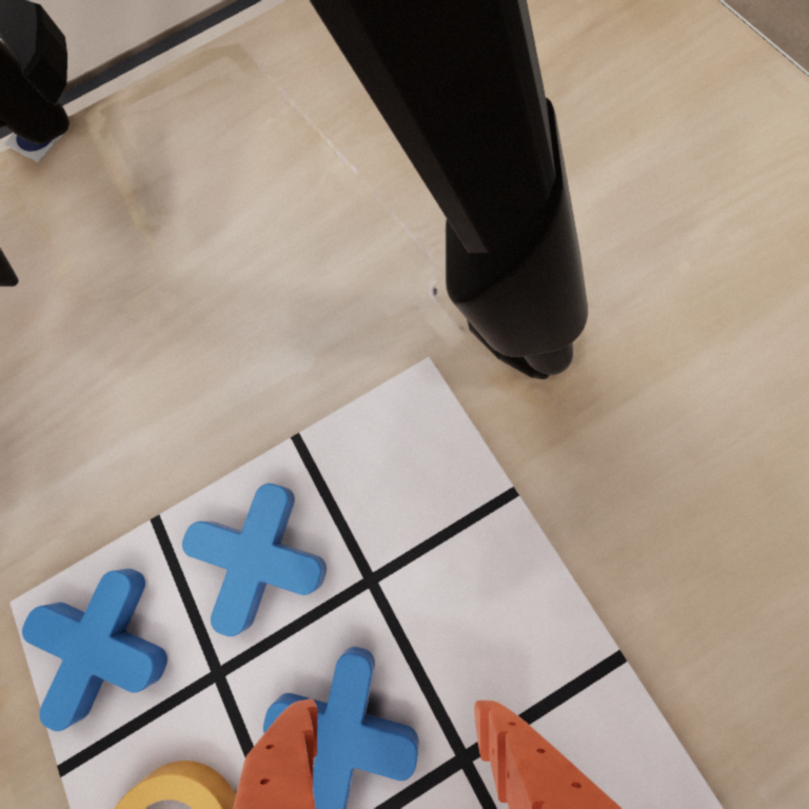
- How far should the hand move laterally to line up with the blue cross at (113, 652)?
A: 9.7 centimeters to the right
B: 9.7 centimeters to the left
- B
- Tell me which way, left or right, the TCP should go for the point at (719, 647).
A: left
B: right
- B
- Relative to where the hand is now, is the point at (202, 543) left or right?
A: left
B: right
- A
- fingers to the point at (643, 245) how far
A: 18.1 centimeters
B: 38.1 centimeters
- A
